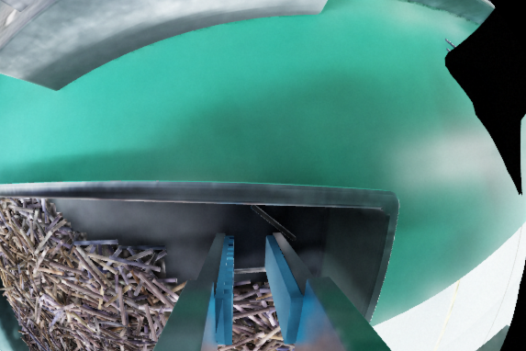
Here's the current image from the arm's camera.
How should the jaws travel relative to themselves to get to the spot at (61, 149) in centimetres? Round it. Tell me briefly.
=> 10 cm to the left, 5 cm up and 1 cm forward, gripper frame.
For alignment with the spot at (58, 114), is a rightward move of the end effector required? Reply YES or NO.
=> NO
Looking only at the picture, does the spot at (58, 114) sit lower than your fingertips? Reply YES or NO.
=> NO.
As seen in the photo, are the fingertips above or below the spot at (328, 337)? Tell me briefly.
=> The fingertips appear above the spot at (328, 337) in the photo.
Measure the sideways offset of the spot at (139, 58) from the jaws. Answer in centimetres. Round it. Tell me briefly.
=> I'd say 5 cm to the left.
